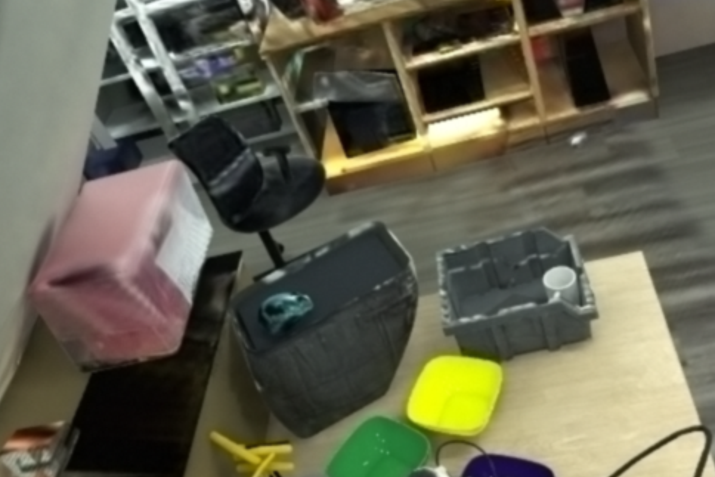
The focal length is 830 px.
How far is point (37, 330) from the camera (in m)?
2.119
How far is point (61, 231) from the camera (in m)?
1.967
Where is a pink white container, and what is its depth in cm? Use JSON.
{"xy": [101, 287], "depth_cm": 178.2}
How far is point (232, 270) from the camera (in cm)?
206.4
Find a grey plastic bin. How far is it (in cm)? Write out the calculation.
Pixel: (503, 279)
Edges: (441, 314), (589, 279)
Size in pixels = sqrt((589 - 441)**2 + (314 - 279)**2) = 152 px
Actual size ~ 36.3 cm
Depth = focal length * actual size / size in pixels = 830 * 36.3 / 152 = 198.2 cm
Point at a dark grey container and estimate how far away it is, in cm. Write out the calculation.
Pixel: (302, 371)
Edges: (252, 376), (417, 286)
Size in pixels = sqrt((417 - 252)**2 + (376 - 286)**2) = 188 px
Actual size ~ 42.7 cm
Depth = focal length * actual size / size in pixels = 830 * 42.7 / 188 = 188.5 cm
